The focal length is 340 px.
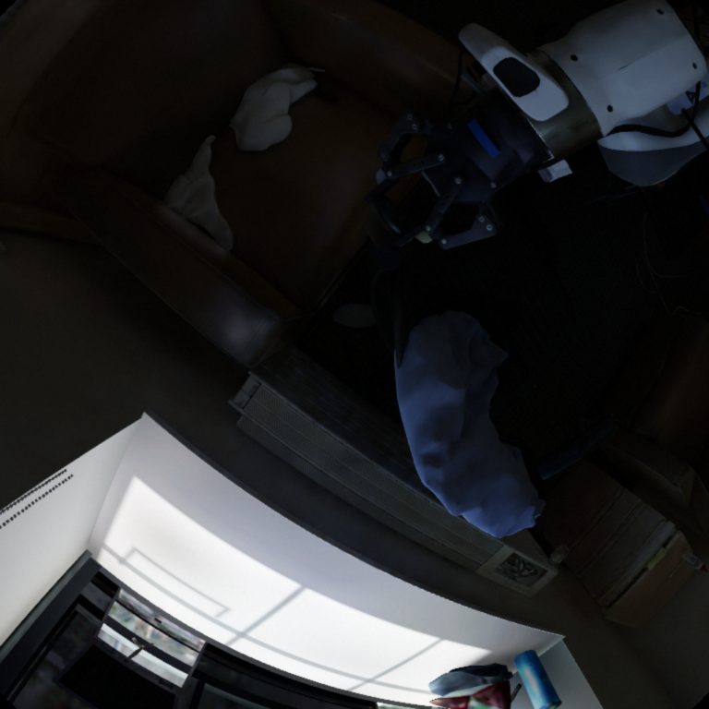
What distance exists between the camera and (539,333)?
787 millimetres

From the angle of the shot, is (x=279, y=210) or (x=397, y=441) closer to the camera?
(x=279, y=210)

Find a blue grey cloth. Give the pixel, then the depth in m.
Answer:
[449,387], 0.332 m

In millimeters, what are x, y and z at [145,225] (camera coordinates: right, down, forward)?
(-385, -237, 508)

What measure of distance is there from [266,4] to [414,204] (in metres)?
0.86

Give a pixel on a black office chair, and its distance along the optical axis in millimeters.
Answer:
(386, 230), 332 millimeters

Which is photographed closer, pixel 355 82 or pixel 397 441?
pixel 355 82

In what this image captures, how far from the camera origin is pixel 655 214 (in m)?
0.48

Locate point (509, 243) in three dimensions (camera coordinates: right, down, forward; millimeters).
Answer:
(383, -275, 746)

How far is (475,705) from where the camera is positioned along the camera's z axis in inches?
19.14

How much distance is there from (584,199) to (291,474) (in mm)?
1585

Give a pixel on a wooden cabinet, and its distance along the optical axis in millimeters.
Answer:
(621, 529), 874 millimeters

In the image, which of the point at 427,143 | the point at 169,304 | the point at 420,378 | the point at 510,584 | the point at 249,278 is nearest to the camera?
the point at 427,143

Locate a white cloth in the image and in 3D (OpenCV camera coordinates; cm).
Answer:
(257, 128), at (-23.1, -53.6, 65.5)

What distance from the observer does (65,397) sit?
366mm

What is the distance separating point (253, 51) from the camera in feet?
1.83

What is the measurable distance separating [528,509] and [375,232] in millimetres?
416

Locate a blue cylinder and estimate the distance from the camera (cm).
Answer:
[534, 686], 49.0 cm

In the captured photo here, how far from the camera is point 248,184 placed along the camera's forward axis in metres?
0.73

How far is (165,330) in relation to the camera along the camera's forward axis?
82.0 centimetres

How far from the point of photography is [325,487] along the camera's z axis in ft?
2.23

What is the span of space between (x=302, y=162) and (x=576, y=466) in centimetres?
166.4
